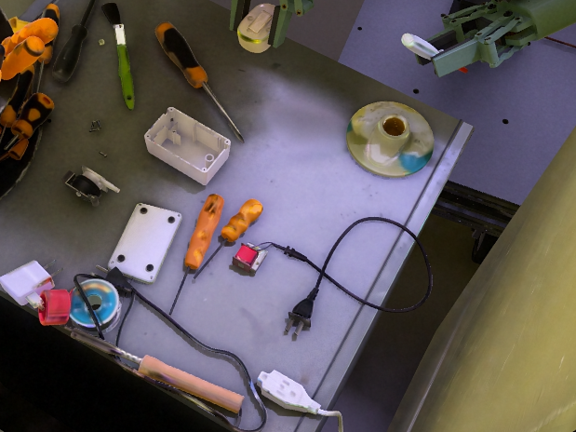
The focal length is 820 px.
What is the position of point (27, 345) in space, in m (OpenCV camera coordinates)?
(-0.371, 0.185, 1.167)

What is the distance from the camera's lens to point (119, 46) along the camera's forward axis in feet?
3.58

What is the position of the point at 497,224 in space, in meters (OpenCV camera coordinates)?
(0.417, 0.017, 1.636)

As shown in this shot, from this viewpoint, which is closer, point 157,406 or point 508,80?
point 157,406

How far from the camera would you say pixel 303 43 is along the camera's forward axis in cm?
217.7

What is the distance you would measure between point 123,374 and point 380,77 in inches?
35.82

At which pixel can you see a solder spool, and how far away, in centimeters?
(102, 291), 90.0 centimeters

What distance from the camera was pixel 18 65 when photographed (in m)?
0.81

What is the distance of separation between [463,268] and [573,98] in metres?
0.46

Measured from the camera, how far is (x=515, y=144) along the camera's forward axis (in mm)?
1613

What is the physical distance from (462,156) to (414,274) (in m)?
0.39

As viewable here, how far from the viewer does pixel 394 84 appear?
5.449 ft

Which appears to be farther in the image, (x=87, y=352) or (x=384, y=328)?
(x=384, y=328)

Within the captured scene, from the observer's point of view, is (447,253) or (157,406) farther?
(447,253)

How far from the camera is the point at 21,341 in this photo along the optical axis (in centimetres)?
116.0

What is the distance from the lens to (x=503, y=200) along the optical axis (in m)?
1.55

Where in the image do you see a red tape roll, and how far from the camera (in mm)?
[58,303], 878 mm

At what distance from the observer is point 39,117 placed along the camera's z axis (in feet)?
3.29

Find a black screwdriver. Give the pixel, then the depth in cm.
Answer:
(65, 69), 104.7 cm

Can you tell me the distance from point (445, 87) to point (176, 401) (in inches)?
37.96

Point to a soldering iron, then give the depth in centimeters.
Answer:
(236, 399), 86.6 centimeters
